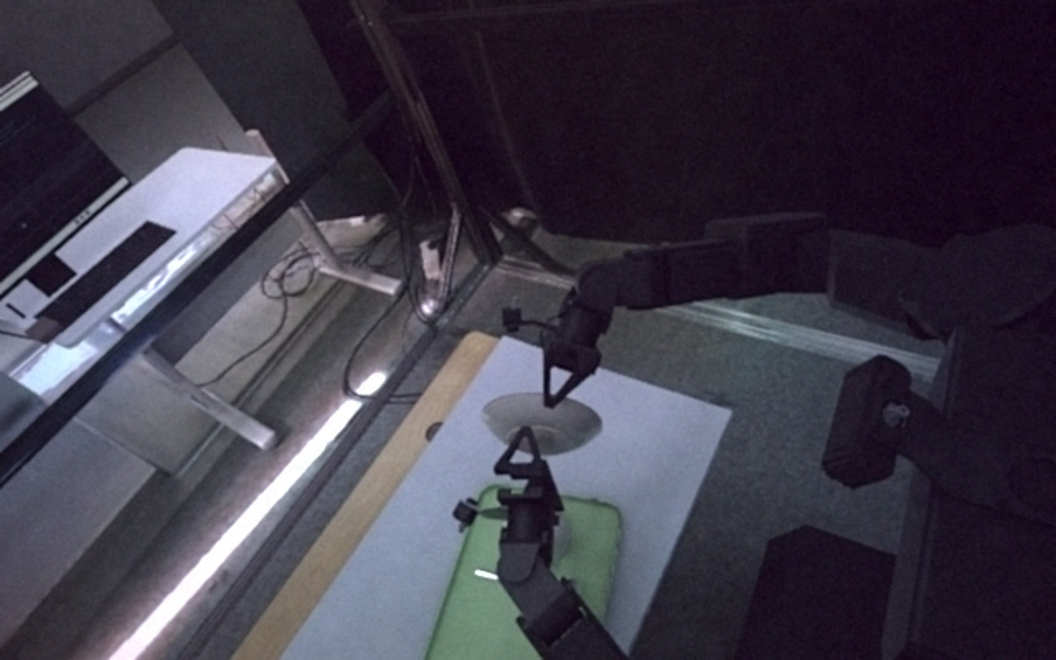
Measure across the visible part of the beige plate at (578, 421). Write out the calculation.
Real size ≈ 17.3 cm
Opposite edges: (481, 414), (598, 434)
Size in the image = √((598 − 481)² + (434 − 414)²) = 119 px
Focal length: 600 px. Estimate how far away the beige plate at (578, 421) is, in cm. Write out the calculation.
Distance = focal length × real size / size in the image = 600 × 17.3 / 119 = 87.2 cm
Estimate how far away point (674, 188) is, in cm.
204.6
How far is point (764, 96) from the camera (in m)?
1.688
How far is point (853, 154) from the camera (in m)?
1.729
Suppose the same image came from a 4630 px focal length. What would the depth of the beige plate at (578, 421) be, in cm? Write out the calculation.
Distance = focal length × real size / size in the image = 4630 × 17.3 / 119 = 673.1 cm
